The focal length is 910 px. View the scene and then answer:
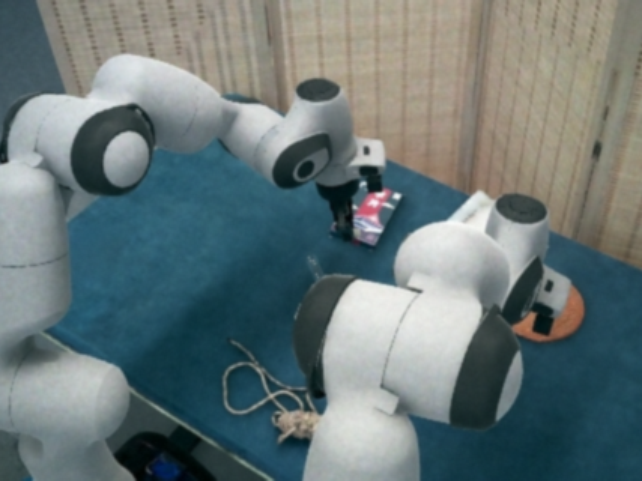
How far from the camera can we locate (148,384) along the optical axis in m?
1.568

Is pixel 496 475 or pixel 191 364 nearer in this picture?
pixel 496 475

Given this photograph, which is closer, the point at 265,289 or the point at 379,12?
the point at 265,289

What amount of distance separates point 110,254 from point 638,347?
0.992 metres

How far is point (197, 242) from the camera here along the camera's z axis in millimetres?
1778

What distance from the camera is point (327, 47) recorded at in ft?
6.872

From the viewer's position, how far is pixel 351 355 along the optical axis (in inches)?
32.17

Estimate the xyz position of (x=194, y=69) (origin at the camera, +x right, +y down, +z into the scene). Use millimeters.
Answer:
(-290, -391, 2082)

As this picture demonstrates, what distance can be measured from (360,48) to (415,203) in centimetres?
47.8

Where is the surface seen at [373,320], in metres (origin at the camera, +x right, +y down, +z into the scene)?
(0.047, 0.072, 0.816)

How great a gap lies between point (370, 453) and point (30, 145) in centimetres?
58.3

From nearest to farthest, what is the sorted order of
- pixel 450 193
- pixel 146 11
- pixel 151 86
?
pixel 151 86
pixel 450 193
pixel 146 11

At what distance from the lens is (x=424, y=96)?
7.285 ft

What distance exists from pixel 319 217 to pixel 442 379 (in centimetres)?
103.6

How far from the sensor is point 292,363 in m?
1.581

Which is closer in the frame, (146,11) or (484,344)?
(484,344)

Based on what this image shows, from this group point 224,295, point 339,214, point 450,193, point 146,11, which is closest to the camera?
point 339,214

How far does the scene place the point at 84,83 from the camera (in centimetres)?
209.7

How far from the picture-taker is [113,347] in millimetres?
1622

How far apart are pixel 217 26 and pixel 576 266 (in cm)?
92.9

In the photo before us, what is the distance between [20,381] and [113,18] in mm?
1074

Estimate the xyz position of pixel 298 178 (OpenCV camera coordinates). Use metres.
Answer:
(-0.035, -0.097, 1.404)

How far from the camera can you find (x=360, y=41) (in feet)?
6.850
